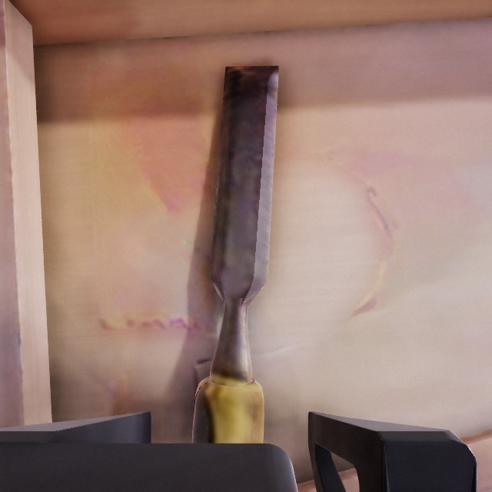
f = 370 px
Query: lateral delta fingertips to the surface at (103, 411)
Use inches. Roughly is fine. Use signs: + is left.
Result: 2
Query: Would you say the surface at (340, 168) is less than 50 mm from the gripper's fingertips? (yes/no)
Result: No
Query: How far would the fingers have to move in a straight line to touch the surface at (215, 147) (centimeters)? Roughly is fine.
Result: 12
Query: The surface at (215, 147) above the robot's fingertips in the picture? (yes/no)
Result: Yes
